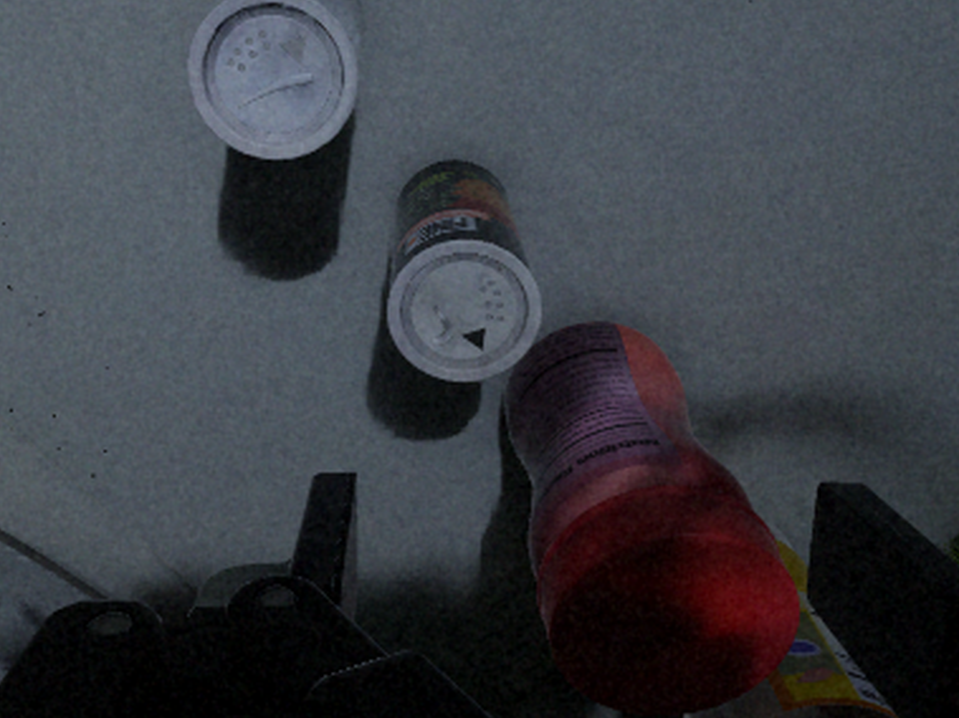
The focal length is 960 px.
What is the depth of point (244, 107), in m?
0.24
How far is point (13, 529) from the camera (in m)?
0.37
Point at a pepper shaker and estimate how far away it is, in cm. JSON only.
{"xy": [482, 327], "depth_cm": 26.5}
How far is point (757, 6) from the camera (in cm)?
31.2
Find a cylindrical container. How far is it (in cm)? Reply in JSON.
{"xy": [289, 72], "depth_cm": 23.7}
